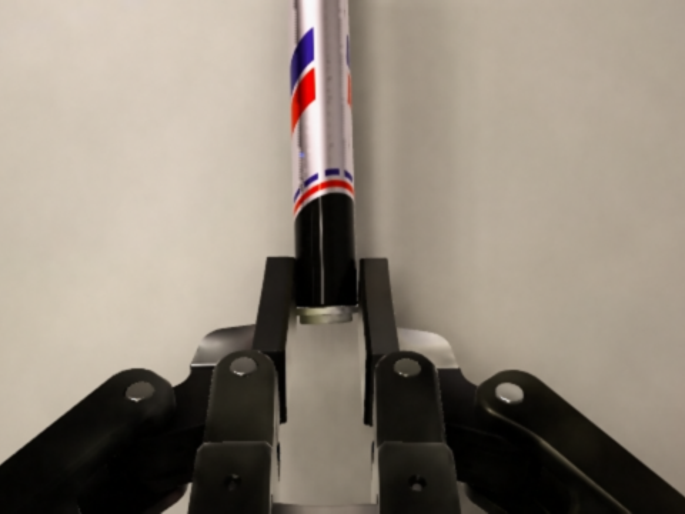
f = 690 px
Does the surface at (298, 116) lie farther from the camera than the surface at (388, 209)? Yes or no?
no
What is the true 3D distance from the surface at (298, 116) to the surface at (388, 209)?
4.9 centimetres
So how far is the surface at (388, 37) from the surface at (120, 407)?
13.9 centimetres
